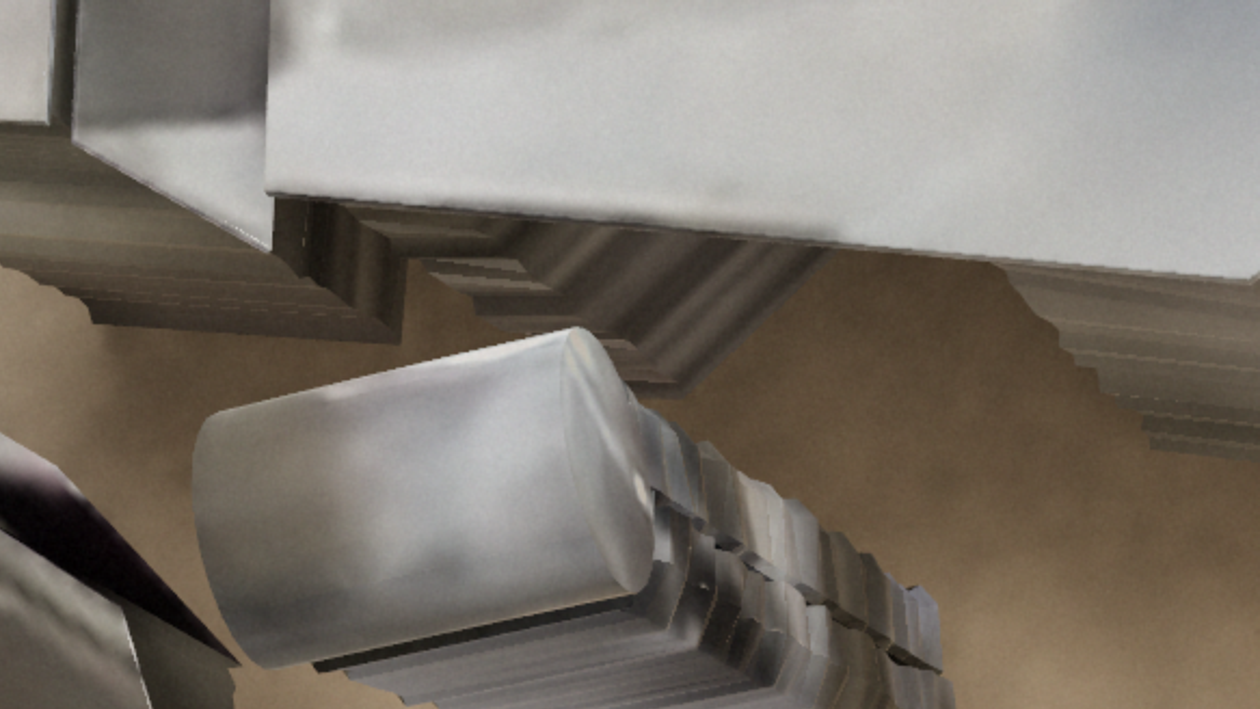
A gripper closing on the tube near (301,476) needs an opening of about 2.9 cm.
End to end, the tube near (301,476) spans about 5.1 cm.
